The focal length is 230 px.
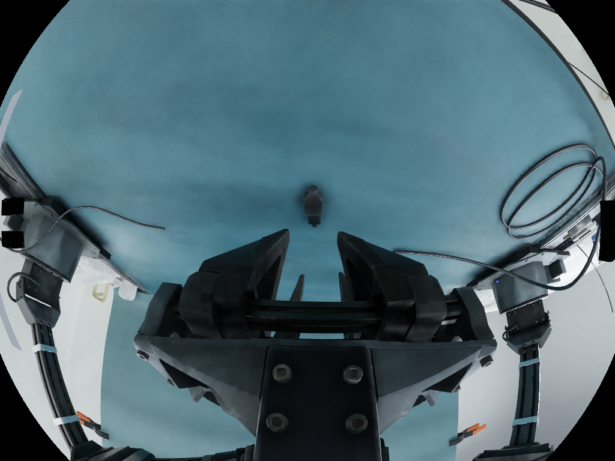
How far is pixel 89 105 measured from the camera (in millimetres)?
104

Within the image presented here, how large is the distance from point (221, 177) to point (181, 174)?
0.04 metres

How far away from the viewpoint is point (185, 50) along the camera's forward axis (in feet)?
0.30

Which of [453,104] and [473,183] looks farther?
[473,183]

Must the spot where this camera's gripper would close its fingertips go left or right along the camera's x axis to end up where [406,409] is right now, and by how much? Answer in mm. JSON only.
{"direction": "right", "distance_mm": 25}

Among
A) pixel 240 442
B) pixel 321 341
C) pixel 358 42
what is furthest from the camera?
pixel 240 442

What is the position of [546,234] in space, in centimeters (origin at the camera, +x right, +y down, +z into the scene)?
(43.7, 0.7, 25.3)

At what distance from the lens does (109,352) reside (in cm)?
46.2

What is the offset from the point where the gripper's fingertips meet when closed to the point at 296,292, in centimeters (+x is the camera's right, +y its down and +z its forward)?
(-1.7, 5.3, 4.8)

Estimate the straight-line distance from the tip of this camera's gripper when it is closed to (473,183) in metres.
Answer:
0.17

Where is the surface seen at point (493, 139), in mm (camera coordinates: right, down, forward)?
(155, -76, 135)

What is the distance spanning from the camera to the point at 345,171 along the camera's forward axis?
184 mm

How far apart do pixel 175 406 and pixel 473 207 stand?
2.664 ft

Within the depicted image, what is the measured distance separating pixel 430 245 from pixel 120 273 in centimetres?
65.2

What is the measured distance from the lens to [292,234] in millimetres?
273

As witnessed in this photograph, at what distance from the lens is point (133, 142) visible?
5.78 inches

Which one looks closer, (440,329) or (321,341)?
(321,341)

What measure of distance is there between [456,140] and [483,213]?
0.14 metres

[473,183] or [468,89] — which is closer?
[468,89]

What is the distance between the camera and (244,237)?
283 millimetres

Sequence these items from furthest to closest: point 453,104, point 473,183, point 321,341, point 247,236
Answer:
point 247,236 → point 473,183 → point 453,104 → point 321,341

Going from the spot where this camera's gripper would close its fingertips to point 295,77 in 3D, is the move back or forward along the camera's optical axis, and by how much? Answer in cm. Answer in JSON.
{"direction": "back", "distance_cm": 5.0}

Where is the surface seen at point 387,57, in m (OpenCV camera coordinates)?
(0.046, -0.100, 0.100)

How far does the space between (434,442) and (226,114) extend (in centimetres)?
98.1

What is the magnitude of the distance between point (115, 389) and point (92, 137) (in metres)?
0.76

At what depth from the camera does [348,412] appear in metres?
0.04

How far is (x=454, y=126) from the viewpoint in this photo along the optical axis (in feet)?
0.44
